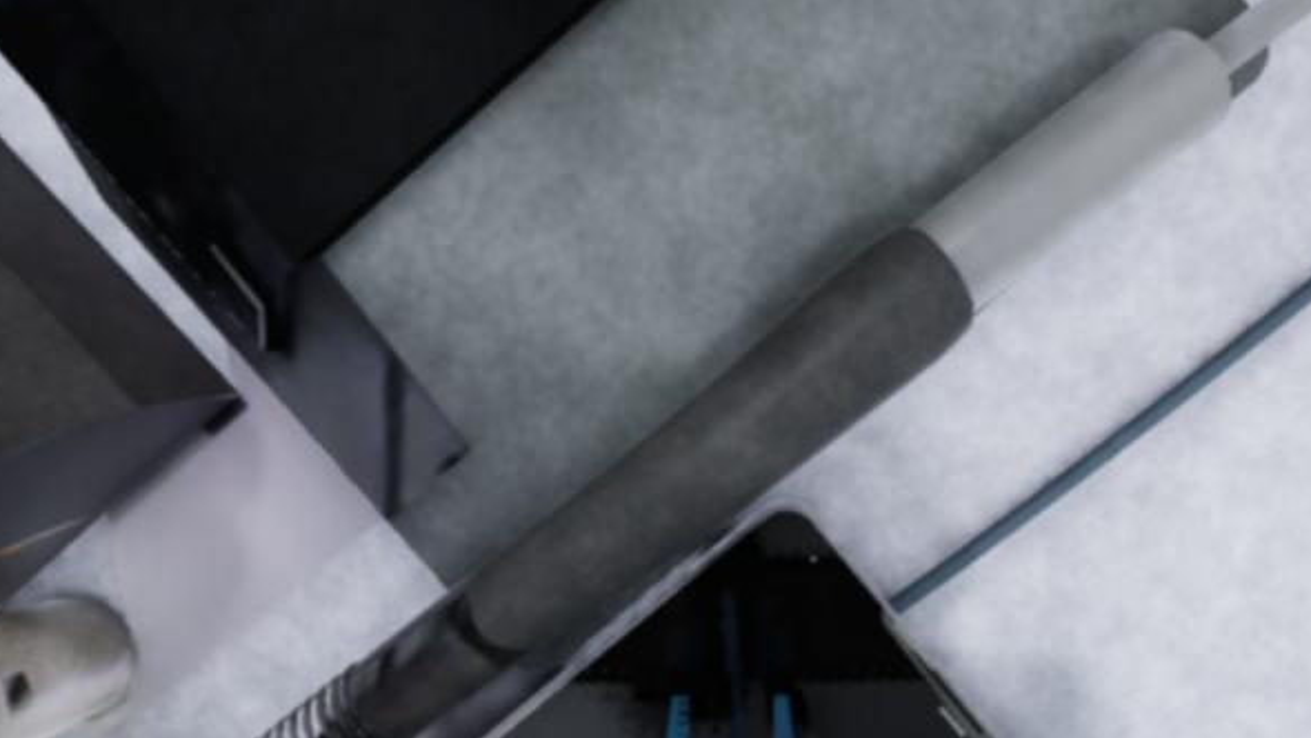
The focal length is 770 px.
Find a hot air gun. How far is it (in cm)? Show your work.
Location: (374, 712)
Edges: (697, 393), (773, 488)
Span in the image = sqrt((773 - 697)^2 + (488 - 393)^2) = 122 px
Physical span ≈ 2.4 cm
Distance from the camera = focal length * physical span / span in the image = 770 * 2.4 / 122 = 15.1 cm
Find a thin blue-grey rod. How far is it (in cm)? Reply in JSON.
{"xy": [994, 539], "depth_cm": 18.8}
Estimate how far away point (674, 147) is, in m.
0.168
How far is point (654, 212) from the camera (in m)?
0.169
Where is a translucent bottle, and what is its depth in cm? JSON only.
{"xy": [27, 659], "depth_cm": 16.6}
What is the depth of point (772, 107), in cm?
16.7
